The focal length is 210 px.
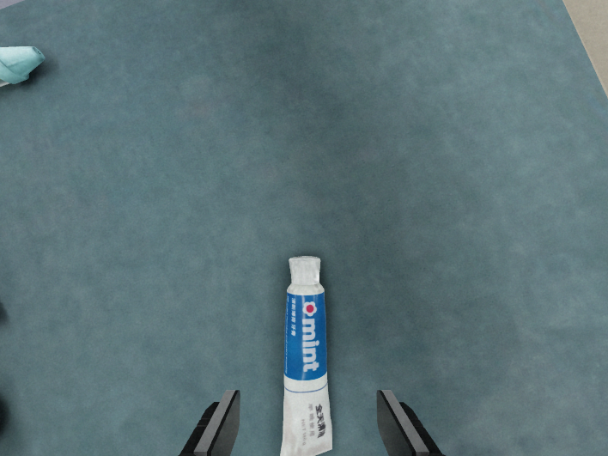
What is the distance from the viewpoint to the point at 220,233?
23.8 cm

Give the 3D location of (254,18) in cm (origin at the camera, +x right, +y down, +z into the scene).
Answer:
(-6.0, -24.8, 25.8)

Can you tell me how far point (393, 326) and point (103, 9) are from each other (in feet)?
1.640

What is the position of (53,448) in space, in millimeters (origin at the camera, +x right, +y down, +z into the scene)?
(-266, 234, 218)

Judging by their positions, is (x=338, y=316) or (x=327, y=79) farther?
(x=327, y=79)

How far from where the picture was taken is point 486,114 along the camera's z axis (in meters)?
0.251

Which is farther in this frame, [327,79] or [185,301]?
[327,79]

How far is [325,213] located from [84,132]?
0.958 ft

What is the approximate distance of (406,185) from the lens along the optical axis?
0.800 ft

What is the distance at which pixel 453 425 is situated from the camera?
224 mm

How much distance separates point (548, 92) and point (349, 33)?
0.782 ft

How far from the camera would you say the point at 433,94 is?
25.2 centimetres

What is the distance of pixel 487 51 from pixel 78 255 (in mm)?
521

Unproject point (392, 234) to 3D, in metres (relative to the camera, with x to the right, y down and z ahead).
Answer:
(0.096, 0.008, 0.239)

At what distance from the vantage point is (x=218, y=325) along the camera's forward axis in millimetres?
230

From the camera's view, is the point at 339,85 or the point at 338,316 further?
the point at 339,85

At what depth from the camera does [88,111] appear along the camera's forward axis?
0.813 feet

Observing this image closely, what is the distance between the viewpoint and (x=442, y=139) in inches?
9.78

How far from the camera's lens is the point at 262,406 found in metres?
0.224

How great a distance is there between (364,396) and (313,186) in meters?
0.232

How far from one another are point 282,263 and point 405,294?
0.138m
